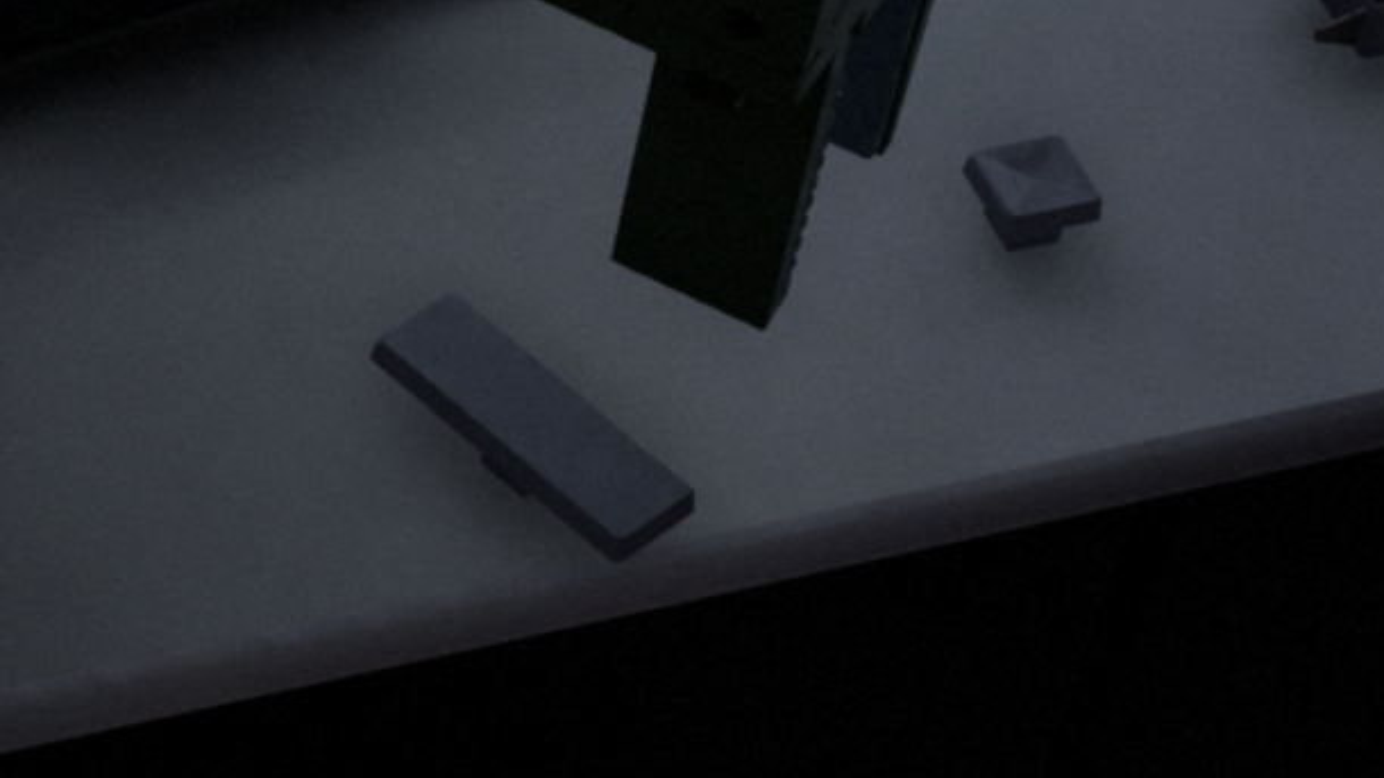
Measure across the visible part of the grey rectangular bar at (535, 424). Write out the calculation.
Physical size ≈ 1.6 cm
Edge pixels: (494, 474), (568, 386)
Apparent size = √((568 - 494)² + (474 - 386)²) = 115 px
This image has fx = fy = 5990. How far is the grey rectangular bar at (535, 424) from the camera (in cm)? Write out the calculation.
Distance = focal length · physical size / apparent size = 5990 · 1.6 / 115 = 83.3 cm
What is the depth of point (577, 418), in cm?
84.9
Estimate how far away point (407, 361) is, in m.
0.849
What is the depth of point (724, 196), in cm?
81.8
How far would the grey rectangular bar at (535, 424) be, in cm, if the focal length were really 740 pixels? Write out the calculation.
Distance = focal length · physical size / apparent size = 740 · 1.6 / 115 = 10.3 cm
